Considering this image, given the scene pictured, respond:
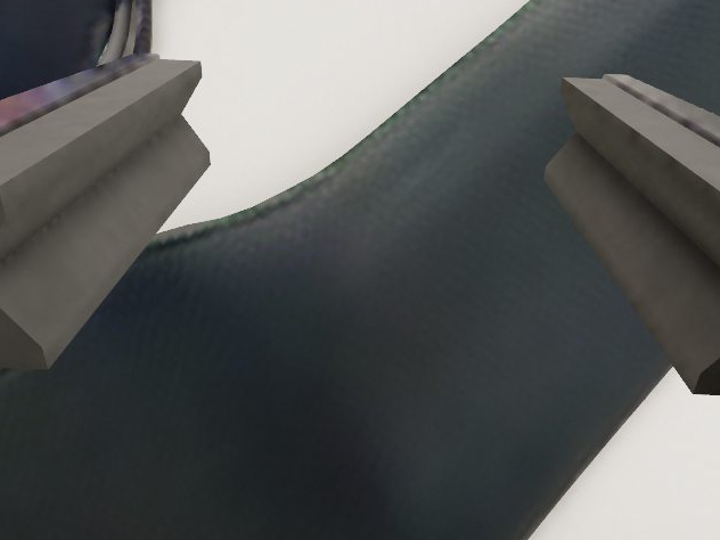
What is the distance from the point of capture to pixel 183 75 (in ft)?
0.31

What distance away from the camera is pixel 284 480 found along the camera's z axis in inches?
6.26

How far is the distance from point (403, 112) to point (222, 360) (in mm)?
99

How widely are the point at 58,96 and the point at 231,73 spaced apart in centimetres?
16.5

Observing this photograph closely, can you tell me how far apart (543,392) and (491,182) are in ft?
0.21

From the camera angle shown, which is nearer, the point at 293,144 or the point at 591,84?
the point at 591,84

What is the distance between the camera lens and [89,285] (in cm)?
6.6

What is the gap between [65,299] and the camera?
0.06 meters

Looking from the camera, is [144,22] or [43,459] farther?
[144,22]

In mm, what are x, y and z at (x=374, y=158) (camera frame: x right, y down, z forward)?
(5, -36, 188)

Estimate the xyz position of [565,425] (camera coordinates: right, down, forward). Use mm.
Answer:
(59, 45, 168)

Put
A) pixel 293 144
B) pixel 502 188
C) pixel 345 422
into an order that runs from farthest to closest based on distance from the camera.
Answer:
pixel 293 144, pixel 502 188, pixel 345 422

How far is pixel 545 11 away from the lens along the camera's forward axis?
0.665ft

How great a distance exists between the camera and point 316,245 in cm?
17.4

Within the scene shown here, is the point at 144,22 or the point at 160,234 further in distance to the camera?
the point at 144,22

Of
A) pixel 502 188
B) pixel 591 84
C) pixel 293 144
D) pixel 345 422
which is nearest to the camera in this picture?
pixel 591 84

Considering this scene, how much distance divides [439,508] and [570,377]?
53mm

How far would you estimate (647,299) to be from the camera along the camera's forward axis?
0.07m

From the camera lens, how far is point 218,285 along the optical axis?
0.558ft

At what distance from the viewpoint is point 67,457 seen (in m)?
0.17

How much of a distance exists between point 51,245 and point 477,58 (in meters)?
0.17

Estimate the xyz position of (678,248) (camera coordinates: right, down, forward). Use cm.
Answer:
(3.8, -0.2, 6.8)

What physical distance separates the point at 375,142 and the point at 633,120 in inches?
4.73
